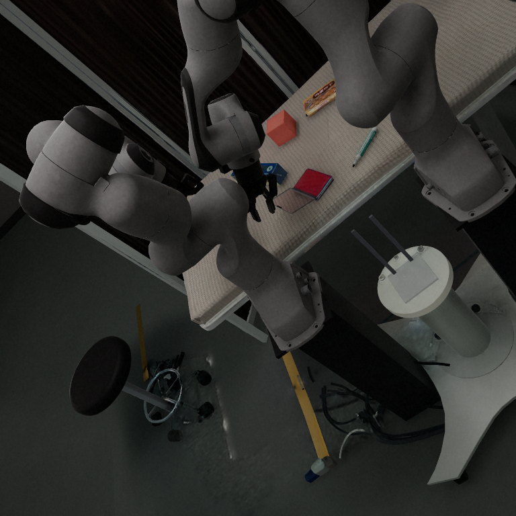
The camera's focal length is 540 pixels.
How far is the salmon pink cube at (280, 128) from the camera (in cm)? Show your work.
Actual size ~ 10.0 cm
Edge pixels: (271, 138), (292, 117)
Size in the image = sqrt((292 - 271)**2 + (138 - 117)**2) = 30 px
Distance = focal length * actual size / size in the image = 540 * 10.0 / 30 = 180.0 cm
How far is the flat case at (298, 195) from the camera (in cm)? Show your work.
Actual size ~ 15.7 cm
Edge pixels: (283, 209), (325, 174)
Size in the image = sqrt((325 - 283)**2 + (209 - 174)**2) = 55 px
Distance = focal length * actual size / size in the image = 540 * 15.7 / 55 = 154.1 cm
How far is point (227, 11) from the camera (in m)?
0.918
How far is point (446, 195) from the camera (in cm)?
116.8
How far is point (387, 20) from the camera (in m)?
1.010
